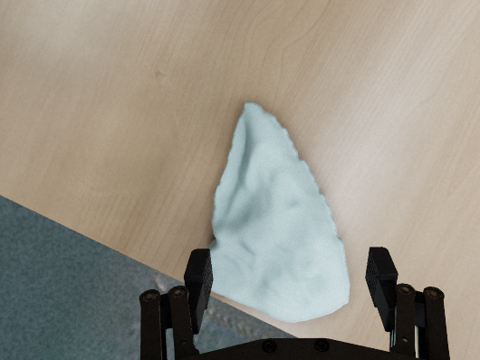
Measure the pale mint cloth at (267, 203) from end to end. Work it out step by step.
Real span ≈ 15.9 cm
Edge pixels: (251, 102), (286, 321)
Span in the image = sqrt((286 - 251)^2 + (321 - 102)^2) = 222 px
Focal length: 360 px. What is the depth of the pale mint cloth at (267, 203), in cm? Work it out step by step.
Depth = focal length * real span / span in the image = 360 * 15.9 / 222 = 25.8 cm
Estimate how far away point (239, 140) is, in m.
0.257
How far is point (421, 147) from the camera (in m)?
0.269
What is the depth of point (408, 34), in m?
0.259
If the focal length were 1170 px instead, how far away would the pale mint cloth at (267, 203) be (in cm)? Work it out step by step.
Depth = focal length * real span / span in the image = 1170 * 15.9 / 222 = 83.8 cm
